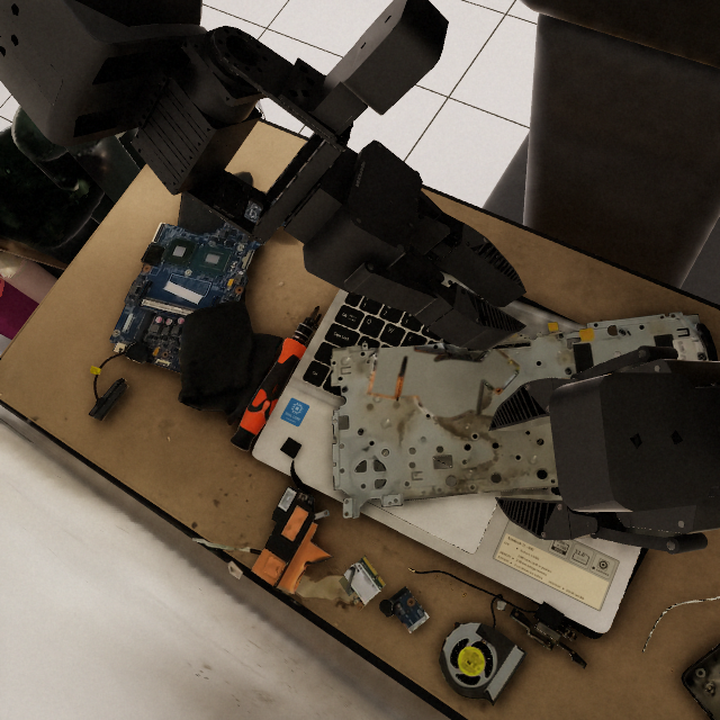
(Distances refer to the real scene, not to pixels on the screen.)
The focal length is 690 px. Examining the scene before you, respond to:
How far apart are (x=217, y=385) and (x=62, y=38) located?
0.283 meters

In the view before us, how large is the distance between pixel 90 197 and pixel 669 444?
1091 millimetres

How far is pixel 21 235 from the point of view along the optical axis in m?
1.170

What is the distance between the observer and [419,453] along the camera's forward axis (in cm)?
51.0

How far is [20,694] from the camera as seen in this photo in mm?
208

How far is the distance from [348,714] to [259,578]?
0.436 ft

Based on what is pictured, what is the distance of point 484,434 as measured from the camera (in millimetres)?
508

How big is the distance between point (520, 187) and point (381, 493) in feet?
2.444

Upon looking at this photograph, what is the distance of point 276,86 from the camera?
1.231 feet

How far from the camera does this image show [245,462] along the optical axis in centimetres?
55.0

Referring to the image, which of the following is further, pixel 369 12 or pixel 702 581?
pixel 369 12

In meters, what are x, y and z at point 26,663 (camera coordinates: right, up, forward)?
(-0.110, -0.100, 0.229)

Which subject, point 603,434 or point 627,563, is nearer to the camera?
point 603,434

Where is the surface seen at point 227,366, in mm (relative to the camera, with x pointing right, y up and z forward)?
(-107, -5, 563)

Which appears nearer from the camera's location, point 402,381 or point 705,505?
point 705,505

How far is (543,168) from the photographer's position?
0.634 m

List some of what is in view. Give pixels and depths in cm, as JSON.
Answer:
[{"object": "heatsink plate", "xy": [294, 511], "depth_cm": 51.9}, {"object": "white green wifi card", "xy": [363, 569], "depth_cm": 50.2}, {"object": "small blue circuit board", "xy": [387, 606], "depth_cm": 48.7}, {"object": "blue motherboard", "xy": [216, 264], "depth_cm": 60.5}, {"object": "grey cooling fan", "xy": [465, 667], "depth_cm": 46.3}]

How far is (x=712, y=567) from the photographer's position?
18.28 inches
